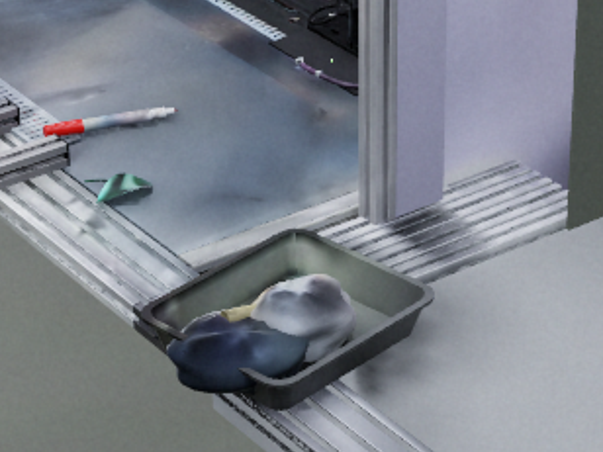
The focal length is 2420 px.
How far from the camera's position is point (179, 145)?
2.776m

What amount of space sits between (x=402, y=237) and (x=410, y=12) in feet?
0.809

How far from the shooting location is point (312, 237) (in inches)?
98.81

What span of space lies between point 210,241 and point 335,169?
209mm

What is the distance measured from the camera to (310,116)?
9.304 feet

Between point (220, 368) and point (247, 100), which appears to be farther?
point (247, 100)

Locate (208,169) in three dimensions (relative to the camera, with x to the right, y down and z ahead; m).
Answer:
(-0.105, -0.064, 2.727)

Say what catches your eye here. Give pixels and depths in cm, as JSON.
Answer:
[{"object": "red marker", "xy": [128, 120], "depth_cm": 281.1}]

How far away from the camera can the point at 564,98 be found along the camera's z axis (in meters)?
2.749

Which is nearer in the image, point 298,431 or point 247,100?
point 298,431

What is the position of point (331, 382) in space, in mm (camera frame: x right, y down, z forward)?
(29, 152, 2353)

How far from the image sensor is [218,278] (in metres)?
2.454

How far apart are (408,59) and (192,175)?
313 mm

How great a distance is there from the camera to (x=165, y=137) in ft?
9.163

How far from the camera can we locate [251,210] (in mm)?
2645

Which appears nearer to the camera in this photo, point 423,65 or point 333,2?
point 423,65

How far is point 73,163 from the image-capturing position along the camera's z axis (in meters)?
2.742

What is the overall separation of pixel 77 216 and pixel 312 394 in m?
0.436
